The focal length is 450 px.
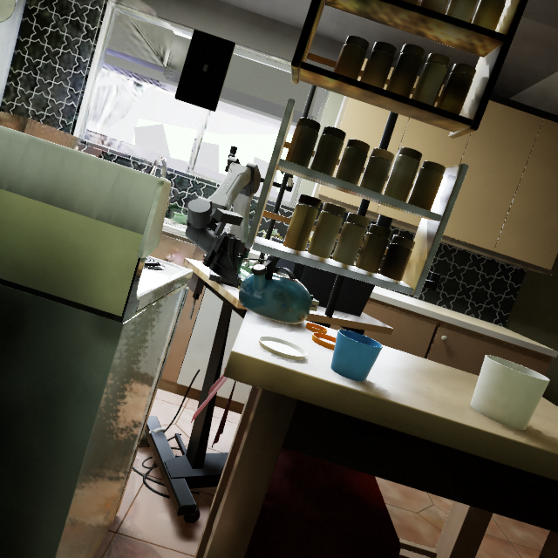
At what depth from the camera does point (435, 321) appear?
2597mm

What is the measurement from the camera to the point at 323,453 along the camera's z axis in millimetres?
850

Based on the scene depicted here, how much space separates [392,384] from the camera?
0.915m

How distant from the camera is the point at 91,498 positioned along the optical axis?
106.2 centimetres

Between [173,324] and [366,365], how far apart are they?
0.776 metres

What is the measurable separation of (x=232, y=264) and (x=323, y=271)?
64.6cm

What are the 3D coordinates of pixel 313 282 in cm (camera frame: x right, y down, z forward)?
(13.2, 1.2, 173.3)

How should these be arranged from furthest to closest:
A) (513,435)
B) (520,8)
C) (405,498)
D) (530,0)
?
(405,498) → (530,0) → (513,435) → (520,8)

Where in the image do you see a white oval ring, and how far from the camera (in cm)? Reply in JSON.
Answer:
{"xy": [295, 351], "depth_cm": 91.1}

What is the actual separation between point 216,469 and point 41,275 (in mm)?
1245

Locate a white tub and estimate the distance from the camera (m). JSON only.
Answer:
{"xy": [501, 391], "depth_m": 0.884}

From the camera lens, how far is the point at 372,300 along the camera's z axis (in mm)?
2585

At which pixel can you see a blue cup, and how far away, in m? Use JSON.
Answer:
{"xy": [350, 351], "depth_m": 0.844}

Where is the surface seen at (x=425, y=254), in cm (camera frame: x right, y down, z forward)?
(25.0, -4.3, 77.1)

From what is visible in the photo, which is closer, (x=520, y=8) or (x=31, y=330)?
(x=520, y=8)

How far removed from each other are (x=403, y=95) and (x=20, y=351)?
0.832m

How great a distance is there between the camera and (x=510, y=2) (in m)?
0.742

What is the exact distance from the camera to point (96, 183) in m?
0.826

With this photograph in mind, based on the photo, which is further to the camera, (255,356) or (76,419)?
(76,419)

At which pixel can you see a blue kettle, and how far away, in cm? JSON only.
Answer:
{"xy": [264, 302], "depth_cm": 113.5}

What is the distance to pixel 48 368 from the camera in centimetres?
85.4
